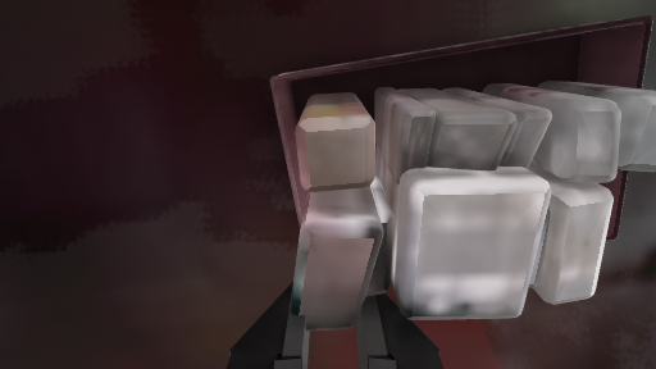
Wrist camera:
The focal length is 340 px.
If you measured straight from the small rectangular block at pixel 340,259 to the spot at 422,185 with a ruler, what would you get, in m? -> 0.035m.
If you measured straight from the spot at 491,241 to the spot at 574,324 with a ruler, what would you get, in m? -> 0.181m.
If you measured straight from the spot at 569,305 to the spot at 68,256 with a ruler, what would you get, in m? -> 0.316m.
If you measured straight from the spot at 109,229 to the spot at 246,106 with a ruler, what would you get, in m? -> 0.113m.
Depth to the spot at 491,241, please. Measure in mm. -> 107mm.
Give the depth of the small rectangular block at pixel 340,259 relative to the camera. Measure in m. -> 0.109m.
